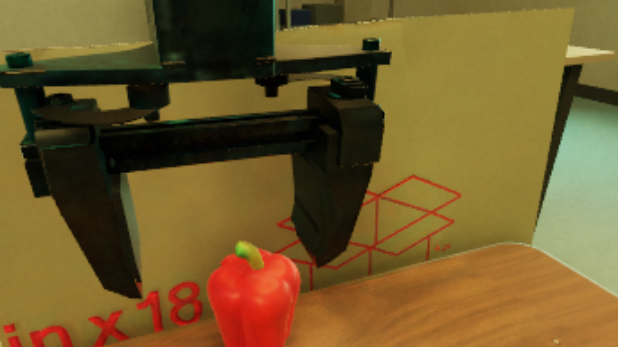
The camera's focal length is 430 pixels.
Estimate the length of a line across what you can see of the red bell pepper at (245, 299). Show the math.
True span ≈ 5.1 cm
Opposite edges: (206, 285), (292, 317)
Span in pixels = √((292 − 206)² + (317 − 285)²) = 92 px
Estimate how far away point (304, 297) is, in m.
0.283
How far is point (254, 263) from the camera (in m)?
0.218
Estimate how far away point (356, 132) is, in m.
0.116
